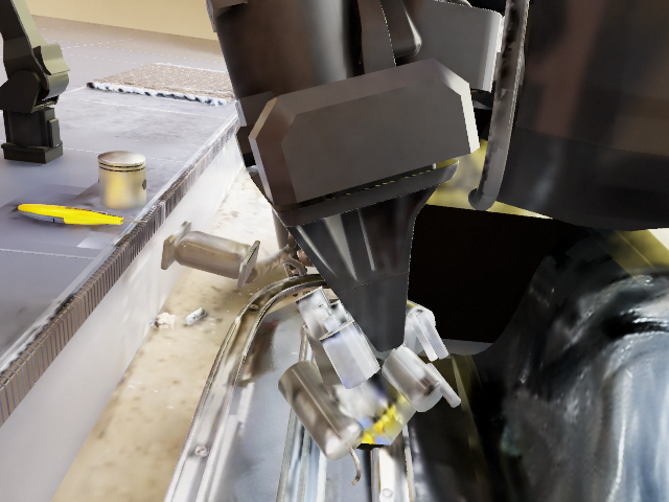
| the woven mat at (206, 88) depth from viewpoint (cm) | 163.0 |
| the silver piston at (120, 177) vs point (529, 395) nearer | point (529, 395) |
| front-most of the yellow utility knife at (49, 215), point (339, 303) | point (339, 303) |
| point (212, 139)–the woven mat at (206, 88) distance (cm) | 59.0 |
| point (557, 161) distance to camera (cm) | 28.1 |
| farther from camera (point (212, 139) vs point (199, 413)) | point (212, 139) |
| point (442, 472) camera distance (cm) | 26.2 |
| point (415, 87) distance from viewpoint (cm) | 14.0 |
